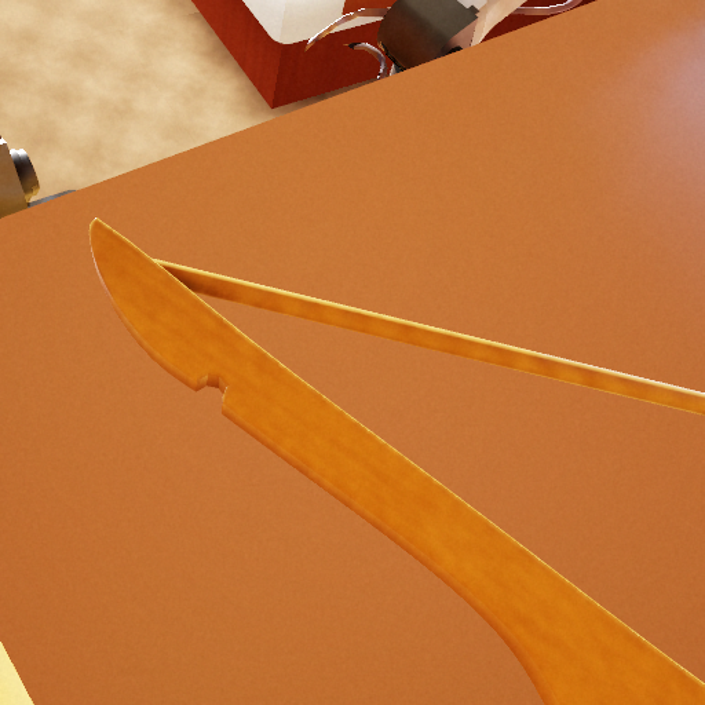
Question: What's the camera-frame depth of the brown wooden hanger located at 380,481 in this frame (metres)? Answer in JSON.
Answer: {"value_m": 0.244}

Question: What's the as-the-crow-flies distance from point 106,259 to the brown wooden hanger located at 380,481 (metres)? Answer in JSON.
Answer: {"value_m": 0.120}

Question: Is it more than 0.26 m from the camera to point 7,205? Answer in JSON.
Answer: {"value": true}

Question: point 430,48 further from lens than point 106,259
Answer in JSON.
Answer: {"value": true}

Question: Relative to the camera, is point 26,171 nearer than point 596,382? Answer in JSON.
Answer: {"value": false}

